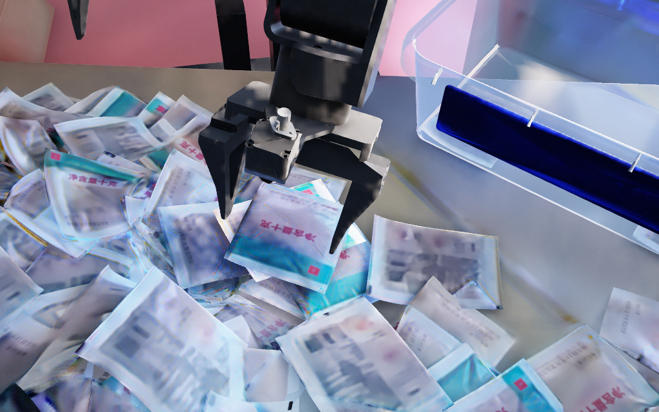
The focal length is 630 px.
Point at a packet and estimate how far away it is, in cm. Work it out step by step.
Pixel: (371, 360)
Edge pixels: (315, 404), (406, 343)
Span in pixels = sqrt((406 - 315)^2 + (404 - 343)^2) = 110 px
Actual span ≈ 8.2 cm
Distance = focal length * actual span / span in pixels = 630 * 8.2 / 110 = 47.0 cm
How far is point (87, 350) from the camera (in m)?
0.380
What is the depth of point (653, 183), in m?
0.464
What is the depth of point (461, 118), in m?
0.536
